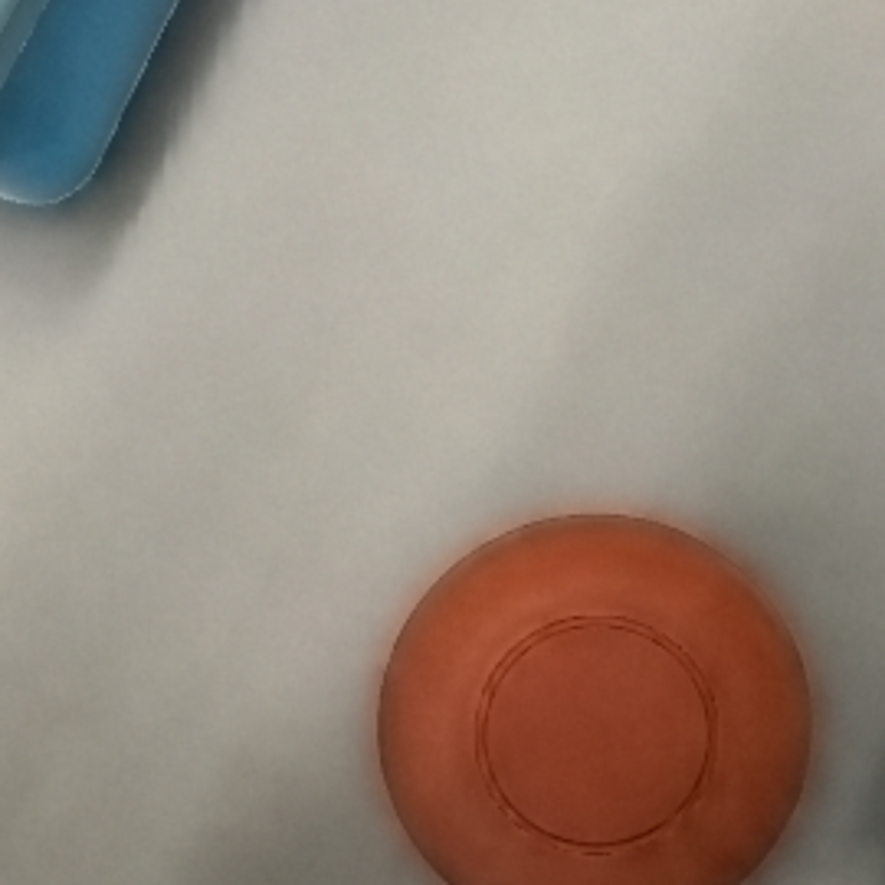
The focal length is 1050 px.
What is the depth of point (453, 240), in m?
0.242
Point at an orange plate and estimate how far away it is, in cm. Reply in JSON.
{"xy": [604, 781], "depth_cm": 22.0}
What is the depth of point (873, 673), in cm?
23.2
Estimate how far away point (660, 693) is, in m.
0.222
